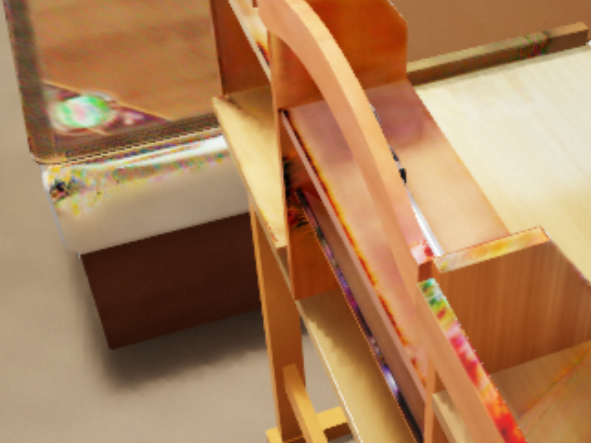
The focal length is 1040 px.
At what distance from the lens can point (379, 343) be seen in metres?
0.888

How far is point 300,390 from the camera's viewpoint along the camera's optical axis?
5.333 ft

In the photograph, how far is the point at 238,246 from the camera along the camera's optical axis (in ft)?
6.325

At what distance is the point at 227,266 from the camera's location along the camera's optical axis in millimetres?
1955

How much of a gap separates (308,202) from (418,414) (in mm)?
260

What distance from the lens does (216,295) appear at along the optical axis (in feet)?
6.561

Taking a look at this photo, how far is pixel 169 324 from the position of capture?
2.016m

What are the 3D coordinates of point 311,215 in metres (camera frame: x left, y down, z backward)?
(-0.016, -0.006, -0.998)

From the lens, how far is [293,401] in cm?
164.5

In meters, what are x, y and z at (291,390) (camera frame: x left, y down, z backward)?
(0.005, 0.262, -1.632)

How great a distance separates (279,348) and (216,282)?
1.241 feet

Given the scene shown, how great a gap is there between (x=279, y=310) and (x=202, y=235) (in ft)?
1.189

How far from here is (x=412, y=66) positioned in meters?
1.382

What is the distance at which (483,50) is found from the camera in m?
1.398

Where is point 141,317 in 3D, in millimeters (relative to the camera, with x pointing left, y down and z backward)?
(284, 178, -1981)
